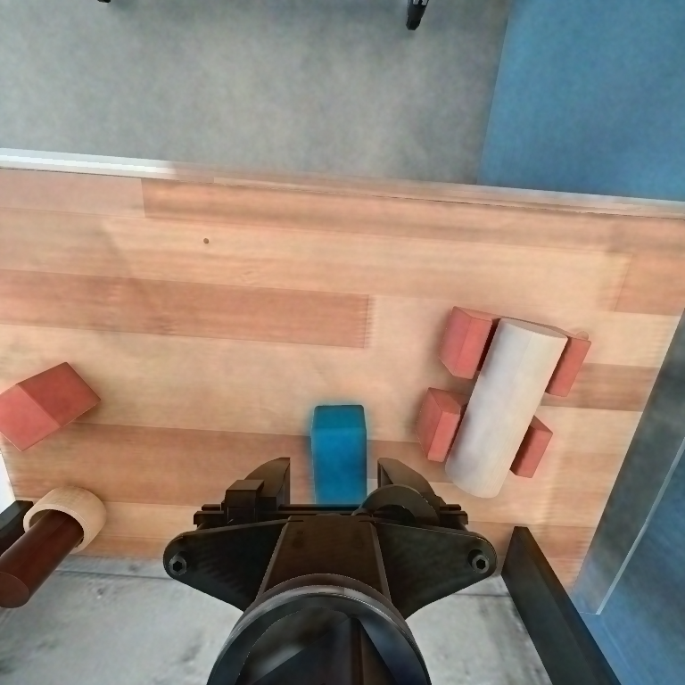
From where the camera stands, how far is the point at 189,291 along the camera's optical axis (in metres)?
0.174

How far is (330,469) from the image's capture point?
175 mm

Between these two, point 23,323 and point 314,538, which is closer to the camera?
point 314,538

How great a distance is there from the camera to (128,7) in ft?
1.842

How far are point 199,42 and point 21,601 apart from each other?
786 millimetres

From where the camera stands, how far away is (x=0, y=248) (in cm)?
16.7

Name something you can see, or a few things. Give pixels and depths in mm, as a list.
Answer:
- dark red cylinder (40,553): 181 mm
- tan ring (70,499): 203 mm
- red cube (31,411): 161 mm
- blue block (346,469): 175 mm
- pale cylinder (527,371): 145 mm

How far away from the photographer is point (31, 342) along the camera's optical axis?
0.599ft

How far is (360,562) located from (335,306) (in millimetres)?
122

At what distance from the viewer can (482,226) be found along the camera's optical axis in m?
0.164

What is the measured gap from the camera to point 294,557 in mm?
81

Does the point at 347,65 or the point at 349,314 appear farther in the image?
the point at 347,65

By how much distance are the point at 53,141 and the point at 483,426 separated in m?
0.885

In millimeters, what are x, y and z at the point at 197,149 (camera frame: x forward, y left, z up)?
(628, 280, 373)

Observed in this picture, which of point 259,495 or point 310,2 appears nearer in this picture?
point 259,495

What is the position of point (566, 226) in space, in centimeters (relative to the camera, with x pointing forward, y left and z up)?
(16.4, -11.3, 5.9)

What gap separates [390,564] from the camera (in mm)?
100

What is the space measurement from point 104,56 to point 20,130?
0.718 ft
